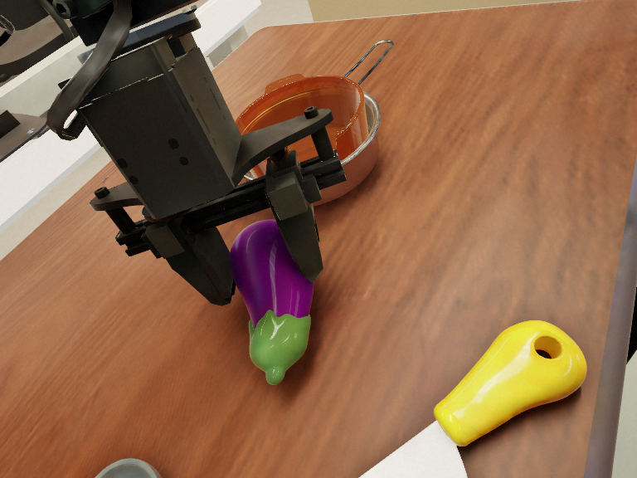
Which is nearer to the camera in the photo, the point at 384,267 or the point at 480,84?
the point at 384,267

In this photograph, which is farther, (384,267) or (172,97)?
(384,267)

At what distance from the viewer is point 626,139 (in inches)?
8.10

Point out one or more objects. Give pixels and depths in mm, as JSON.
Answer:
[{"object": "purple eggplant", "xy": [289, 321], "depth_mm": 159}, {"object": "yellow-handled knife", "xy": [508, 387], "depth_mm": 133}]

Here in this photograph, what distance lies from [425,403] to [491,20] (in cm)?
32.0

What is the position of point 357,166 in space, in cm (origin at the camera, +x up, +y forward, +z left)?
(4.3, 23.0, -2.3)

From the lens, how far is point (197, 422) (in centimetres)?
17.3

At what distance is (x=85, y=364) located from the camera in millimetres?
213

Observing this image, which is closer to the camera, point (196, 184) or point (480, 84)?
point (196, 184)

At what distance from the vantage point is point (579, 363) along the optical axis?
131 mm

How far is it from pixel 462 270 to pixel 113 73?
15.7cm

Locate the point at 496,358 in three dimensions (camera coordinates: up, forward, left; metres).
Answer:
(-0.042, 0.139, -0.063)

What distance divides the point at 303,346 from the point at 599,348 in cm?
11.2

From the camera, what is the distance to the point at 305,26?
440 mm

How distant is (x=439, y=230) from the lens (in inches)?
7.99

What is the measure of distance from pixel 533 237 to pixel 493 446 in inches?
3.77

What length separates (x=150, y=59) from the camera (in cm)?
10.1

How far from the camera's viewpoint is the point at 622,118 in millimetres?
216
